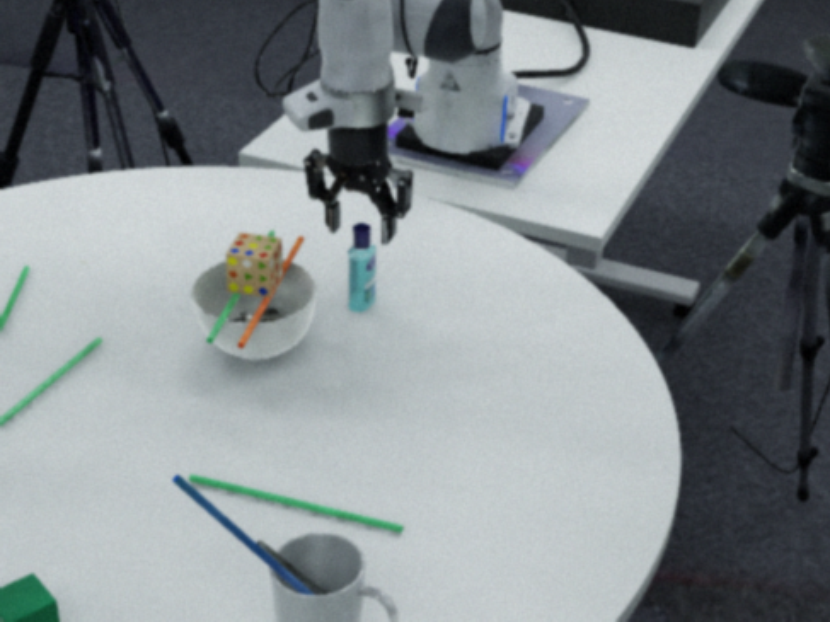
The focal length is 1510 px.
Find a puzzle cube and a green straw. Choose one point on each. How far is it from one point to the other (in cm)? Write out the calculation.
Puzzle cube: at (244, 256), depth ≈ 179.7 cm
Green straw: at (273, 498), depth ≈ 164.6 cm
Gap across the image ≈ 27.3 cm
Depth gap = 179.7 − 164.6 = 15.1 cm
Total distance = √(gap across the image² + depth gap²) = √(27.3² + 15.1²) = 31.2 cm
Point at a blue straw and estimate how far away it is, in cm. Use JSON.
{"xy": [278, 568], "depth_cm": 142.0}
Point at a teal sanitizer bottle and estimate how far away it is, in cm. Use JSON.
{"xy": [365, 278], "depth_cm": 194.7}
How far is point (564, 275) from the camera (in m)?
2.08
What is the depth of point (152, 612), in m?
1.50
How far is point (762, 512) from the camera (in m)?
2.81
